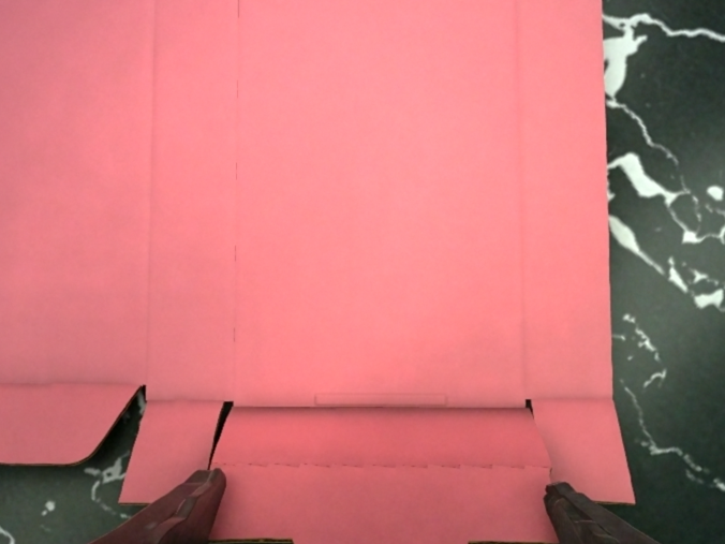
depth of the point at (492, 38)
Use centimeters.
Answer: 18.0 centimeters
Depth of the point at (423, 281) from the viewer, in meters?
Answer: 0.175 meters
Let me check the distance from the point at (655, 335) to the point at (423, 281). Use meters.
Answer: 0.064 meters
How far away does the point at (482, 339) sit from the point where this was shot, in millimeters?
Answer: 174 millimeters
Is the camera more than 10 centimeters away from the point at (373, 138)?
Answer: yes
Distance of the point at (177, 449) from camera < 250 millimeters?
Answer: yes
